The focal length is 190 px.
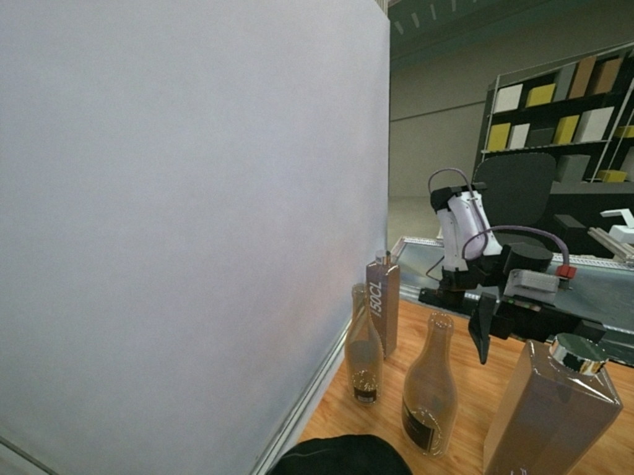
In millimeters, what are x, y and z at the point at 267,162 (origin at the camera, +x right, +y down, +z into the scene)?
(-88, -131, 336)

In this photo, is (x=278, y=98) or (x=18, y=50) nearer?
(x=18, y=50)

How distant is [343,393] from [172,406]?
0.36m

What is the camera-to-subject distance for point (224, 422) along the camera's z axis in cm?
33.3

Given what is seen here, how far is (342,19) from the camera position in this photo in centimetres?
45.4

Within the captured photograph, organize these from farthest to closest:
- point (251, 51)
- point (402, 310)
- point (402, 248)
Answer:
1. point (402, 248)
2. point (402, 310)
3. point (251, 51)

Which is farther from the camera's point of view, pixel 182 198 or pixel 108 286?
pixel 182 198

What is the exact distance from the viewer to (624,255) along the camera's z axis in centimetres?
73.4

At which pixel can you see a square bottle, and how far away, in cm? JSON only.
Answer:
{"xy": [528, 414], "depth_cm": 23.3}

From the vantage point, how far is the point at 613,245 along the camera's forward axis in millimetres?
774

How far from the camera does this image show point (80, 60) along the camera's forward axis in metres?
0.17

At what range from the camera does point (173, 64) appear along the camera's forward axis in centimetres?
21.7

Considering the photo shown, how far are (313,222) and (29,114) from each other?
38.9 cm

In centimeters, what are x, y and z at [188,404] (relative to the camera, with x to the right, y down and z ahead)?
(-18.8, 24.5, 27.9)

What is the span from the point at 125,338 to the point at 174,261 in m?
0.09

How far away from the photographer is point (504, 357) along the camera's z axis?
0.49 meters

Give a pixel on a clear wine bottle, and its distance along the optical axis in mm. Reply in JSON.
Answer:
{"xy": [438, 421], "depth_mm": 296}

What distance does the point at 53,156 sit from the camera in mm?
162

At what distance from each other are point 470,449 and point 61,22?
0.78 metres
